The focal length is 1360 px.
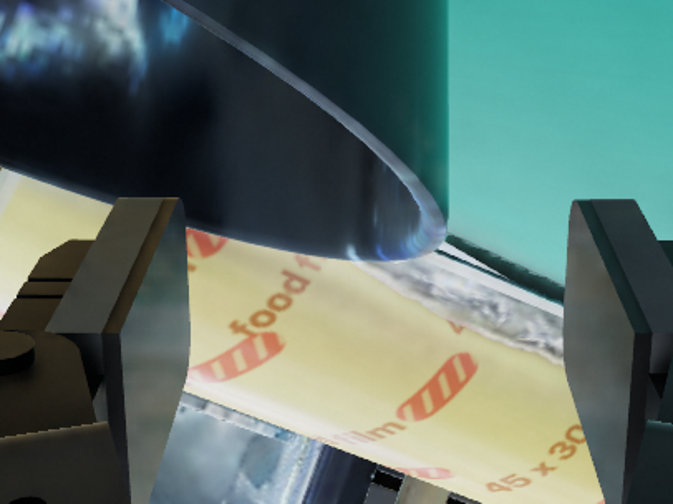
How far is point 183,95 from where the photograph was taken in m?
0.24

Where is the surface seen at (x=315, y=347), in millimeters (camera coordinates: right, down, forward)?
(-8, 38, 554)

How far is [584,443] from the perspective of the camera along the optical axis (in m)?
0.63

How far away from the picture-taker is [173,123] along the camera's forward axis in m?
0.24

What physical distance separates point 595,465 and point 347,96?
0.150 feet

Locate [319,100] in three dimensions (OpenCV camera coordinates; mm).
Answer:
(-2, -14, 126)

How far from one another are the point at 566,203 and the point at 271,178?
0.549 ft

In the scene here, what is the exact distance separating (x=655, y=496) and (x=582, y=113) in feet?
0.72

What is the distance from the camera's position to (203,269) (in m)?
0.52

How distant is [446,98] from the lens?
0.16m

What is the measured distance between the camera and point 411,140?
0.14 metres

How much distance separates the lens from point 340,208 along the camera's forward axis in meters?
0.21

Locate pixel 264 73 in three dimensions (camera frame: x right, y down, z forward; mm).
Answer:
(-12, -30, 232)

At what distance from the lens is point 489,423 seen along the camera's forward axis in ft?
1.98

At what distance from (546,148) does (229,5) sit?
226mm

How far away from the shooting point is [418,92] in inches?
5.69
